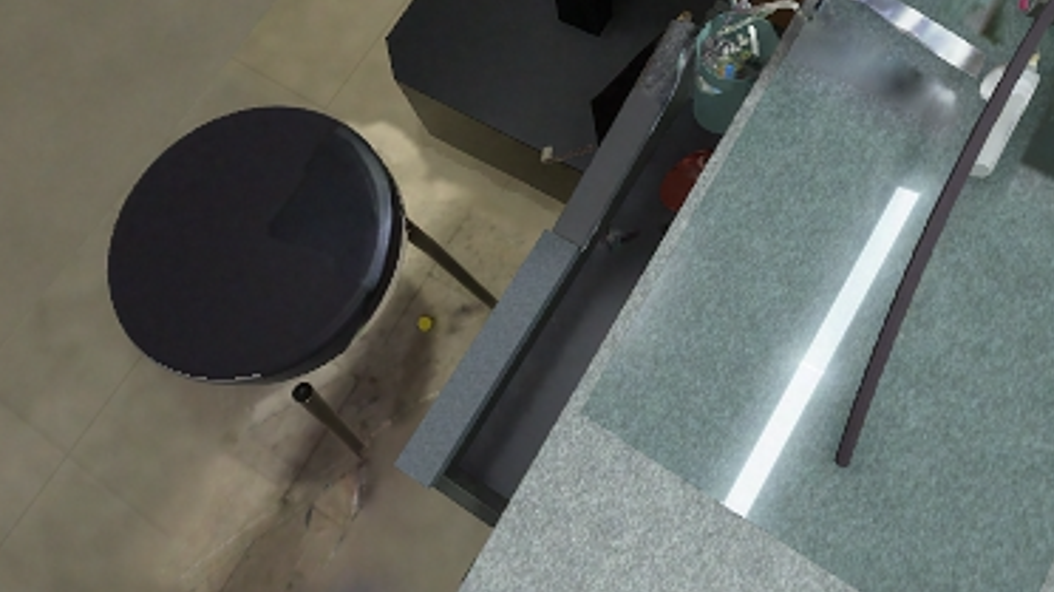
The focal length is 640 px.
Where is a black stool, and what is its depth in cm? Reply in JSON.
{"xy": [315, 236], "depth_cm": 77.9}
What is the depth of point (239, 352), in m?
0.750
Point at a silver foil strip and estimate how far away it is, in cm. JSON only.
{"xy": [902, 21], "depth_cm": 48.0}
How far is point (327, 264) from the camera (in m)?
0.768
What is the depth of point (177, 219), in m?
0.804
